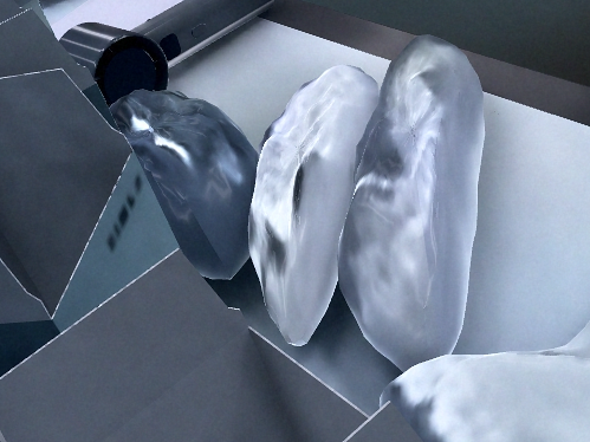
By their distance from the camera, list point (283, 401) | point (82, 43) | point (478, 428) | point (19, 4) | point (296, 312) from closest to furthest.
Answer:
point (283, 401)
point (478, 428)
point (19, 4)
point (296, 312)
point (82, 43)

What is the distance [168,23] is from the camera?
67.8 centimetres

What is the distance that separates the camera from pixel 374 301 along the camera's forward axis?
413 mm

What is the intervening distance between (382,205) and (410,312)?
5.9 centimetres

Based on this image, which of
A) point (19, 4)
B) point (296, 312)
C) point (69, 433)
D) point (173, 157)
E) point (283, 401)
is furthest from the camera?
point (173, 157)

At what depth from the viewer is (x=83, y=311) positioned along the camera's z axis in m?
0.258

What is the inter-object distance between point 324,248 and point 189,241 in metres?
0.066

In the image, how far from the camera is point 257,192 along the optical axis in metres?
0.484

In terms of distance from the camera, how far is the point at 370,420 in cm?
15.2

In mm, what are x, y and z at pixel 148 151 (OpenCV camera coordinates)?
(-75, -35, 503)

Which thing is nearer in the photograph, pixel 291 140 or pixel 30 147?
pixel 30 147

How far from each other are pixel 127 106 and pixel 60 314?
322 mm

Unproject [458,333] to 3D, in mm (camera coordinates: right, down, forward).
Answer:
(69, 48, 412)

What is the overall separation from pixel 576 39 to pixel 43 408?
1906 mm

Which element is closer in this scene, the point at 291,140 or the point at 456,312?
the point at 456,312

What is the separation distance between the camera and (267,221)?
0.464 metres

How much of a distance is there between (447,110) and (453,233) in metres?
0.083

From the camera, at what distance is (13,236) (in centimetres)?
32.8

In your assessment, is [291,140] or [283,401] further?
[291,140]

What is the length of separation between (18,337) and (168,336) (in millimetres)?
62

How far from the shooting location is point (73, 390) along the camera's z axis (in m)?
0.196

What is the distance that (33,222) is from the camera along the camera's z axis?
322 millimetres

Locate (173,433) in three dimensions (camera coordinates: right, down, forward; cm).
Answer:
(-2.7, 4.7, 22.0)
